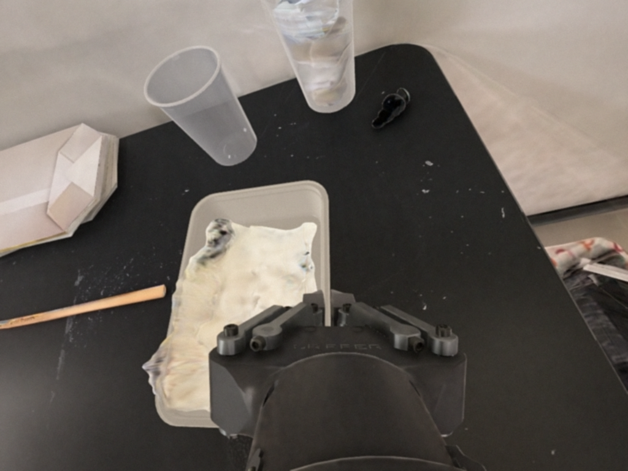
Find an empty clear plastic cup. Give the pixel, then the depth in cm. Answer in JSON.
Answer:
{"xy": [187, 84], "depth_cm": 35.8}

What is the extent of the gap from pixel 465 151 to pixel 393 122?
8.7cm

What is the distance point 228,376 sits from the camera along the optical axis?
10.4 cm

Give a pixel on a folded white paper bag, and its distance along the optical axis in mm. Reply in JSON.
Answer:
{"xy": [35, 206], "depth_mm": 416}

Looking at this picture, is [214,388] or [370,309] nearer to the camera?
[214,388]

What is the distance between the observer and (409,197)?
32.0cm

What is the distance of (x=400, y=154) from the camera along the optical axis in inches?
13.57

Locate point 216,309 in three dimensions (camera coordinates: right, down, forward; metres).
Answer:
(-0.078, 0.059, 0.254)

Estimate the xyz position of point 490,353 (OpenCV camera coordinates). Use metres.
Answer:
(0.137, 0.091, 0.245)

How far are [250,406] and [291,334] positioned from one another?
0.119 feet

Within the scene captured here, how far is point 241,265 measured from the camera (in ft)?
0.89

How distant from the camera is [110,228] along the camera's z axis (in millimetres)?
404

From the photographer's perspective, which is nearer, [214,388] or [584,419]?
[214,388]

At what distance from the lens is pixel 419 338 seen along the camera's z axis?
0.11 metres

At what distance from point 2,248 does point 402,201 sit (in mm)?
493

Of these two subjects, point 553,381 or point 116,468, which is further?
point 116,468

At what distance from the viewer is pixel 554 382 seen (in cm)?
22.8

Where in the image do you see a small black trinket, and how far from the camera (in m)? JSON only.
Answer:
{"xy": [394, 100], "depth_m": 0.356}

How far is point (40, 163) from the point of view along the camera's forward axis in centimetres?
44.6

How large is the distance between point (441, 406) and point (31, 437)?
40.2cm
